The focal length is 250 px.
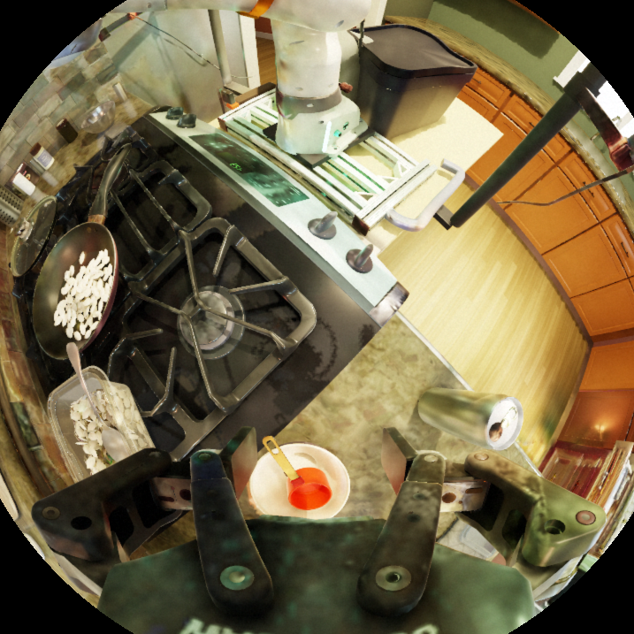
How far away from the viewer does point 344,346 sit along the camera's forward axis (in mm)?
337

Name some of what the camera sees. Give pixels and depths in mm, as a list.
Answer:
- measuring cup (308, 492): 280 mm
- frying pan (65, 256): 261 mm
- tall can (439, 409): 265 mm
- grate (306, 311): 316 mm
- container lid (413, 61): 320 mm

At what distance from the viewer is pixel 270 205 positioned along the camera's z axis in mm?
371

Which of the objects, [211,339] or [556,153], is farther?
[556,153]

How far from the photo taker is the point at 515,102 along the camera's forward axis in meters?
0.72

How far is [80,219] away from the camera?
353mm

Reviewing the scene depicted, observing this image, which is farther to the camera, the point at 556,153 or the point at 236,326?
the point at 556,153

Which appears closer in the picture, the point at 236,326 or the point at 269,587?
the point at 269,587

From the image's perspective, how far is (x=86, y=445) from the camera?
0.20 meters

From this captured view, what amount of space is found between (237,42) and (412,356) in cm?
128.2

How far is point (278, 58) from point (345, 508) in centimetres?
70.8

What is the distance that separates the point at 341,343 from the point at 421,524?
0.30 metres

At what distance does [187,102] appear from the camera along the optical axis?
689mm

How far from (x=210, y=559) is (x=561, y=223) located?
1980mm

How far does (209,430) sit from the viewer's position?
280mm

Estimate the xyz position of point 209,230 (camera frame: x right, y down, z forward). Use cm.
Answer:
(-15.7, -12.6, 33.4)

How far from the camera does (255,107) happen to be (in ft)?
1.67

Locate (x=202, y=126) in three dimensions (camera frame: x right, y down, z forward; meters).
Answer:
(-0.279, -0.459, 0.454)
